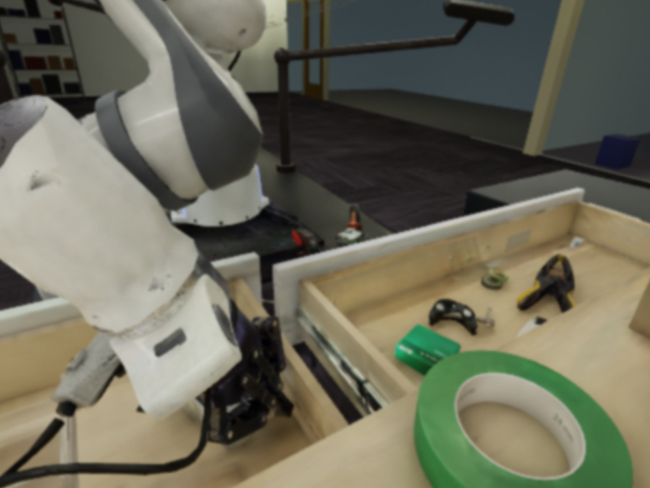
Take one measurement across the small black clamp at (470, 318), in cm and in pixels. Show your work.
Actual size ≈ 9.5 cm
Endpoints: (430, 310), (494, 324)
Apparent size = √((494 − 430)² + (324 − 310)²) = 66 px
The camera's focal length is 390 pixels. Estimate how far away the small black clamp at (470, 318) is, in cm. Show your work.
Distance = focal length × actual size ÷ apparent size = 390 × 9.5 ÷ 66 = 56.1 cm
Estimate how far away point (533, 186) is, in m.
1.24
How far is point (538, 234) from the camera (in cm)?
84.9
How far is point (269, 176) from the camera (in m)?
1.10
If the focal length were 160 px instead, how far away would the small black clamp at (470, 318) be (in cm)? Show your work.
Distance = focal length × actual size ÷ apparent size = 160 × 9.5 ÷ 66 = 23.0 cm
